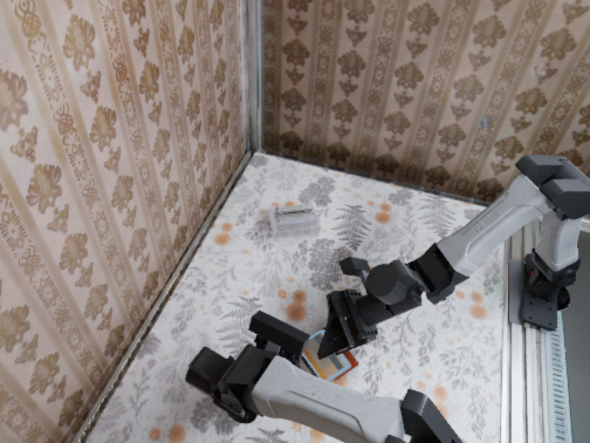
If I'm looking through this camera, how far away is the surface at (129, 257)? 91.5 cm.
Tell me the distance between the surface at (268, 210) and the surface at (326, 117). 30.3 cm.
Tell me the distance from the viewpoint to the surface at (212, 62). 106.3 cm.
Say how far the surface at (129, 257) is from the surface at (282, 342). 37.1 cm.
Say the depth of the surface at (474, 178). 130.2 cm.
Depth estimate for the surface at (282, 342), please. 72.1 cm.
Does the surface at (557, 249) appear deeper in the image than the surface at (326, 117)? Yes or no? No.
